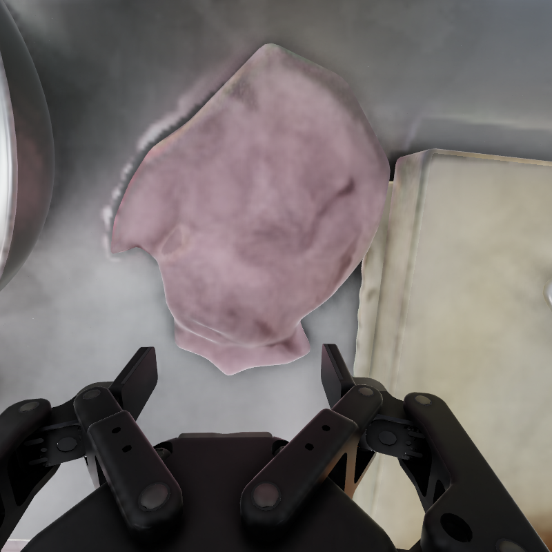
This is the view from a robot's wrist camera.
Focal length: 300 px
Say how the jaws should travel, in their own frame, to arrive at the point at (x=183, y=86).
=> It's 1.1 inches to the left, 5.5 inches up and 0.7 inches forward.
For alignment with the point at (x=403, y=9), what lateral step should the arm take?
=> For the point at (x=403, y=9): 3.2 inches to the right.
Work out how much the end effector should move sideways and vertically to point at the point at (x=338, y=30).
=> Slide 2.0 inches to the right and 6.4 inches up.
